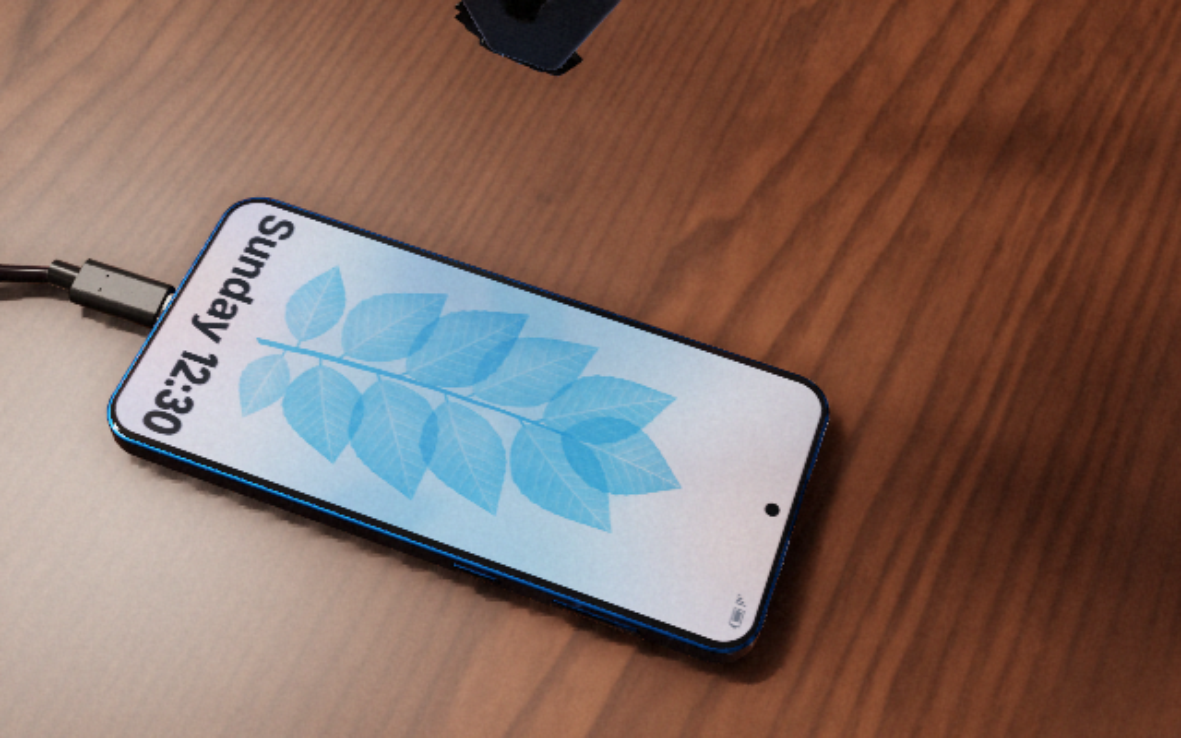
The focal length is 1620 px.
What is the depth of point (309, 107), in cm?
43.2
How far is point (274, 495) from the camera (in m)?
0.364
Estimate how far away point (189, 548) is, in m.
0.367
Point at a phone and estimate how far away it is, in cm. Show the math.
Pixel: (425, 425)
Edges: (160, 316), (793, 532)
Size in the image = sqrt((793 - 160)^2 + (532 - 316)^2) = 669 px
Physical size: about 15.8 cm
Depth = focal length * physical size / size in the image = 1620 * 15.8 / 669 = 38.3 cm
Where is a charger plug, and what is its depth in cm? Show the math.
Pixel: (106, 290)
Edges: (48, 269), (164, 308)
Size in the image = sqrt((164 - 48)^2 + (308 - 269)^2) = 122 px
Physical size: about 3.0 cm
Depth = focal length * physical size / size in the image = 1620 * 3.0 / 122 = 39.8 cm
